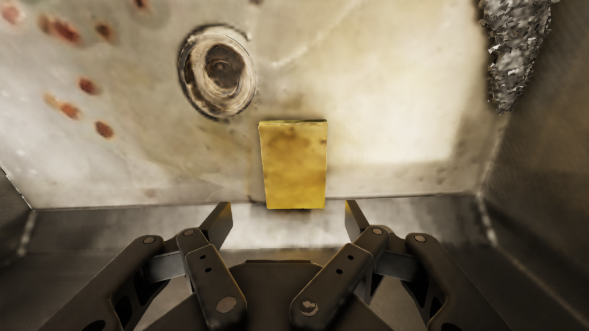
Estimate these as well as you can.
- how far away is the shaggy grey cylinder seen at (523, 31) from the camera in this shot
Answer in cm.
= 16.2
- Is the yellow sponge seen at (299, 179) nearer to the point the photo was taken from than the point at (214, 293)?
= no
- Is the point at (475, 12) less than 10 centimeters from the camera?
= no
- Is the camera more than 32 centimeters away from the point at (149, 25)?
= no
